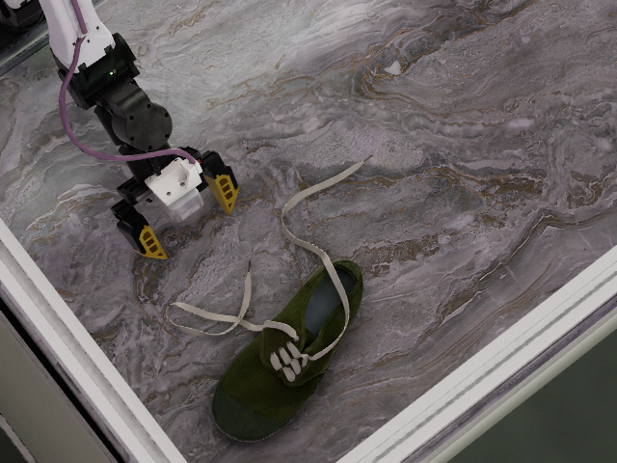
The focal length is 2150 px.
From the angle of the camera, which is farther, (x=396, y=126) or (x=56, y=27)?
(x=396, y=126)

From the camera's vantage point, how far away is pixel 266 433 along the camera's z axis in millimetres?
2636

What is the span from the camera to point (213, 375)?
2.68m

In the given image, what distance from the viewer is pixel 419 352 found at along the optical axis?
106.57 inches

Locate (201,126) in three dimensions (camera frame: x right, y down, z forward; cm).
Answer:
(-13.6, -13.4, 275.2)

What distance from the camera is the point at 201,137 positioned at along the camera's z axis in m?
2.75

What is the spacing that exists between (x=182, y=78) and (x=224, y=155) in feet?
0.38

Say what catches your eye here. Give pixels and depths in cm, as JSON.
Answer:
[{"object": "lace", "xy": [188, 309], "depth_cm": 269.2}]

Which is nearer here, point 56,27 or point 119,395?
point 119,395

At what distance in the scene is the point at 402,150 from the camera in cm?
276.7

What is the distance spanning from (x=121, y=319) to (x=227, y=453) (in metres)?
0.21

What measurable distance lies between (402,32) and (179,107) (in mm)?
308

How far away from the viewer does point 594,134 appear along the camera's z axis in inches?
109.99

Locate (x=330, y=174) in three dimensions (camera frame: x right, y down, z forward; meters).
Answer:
(0.028, -0.073, 2.752)

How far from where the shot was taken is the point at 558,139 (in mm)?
2788

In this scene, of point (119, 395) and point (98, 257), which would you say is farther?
point (98, 257)

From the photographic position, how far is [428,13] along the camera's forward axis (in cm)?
281.4

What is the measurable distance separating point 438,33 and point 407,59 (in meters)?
0.06
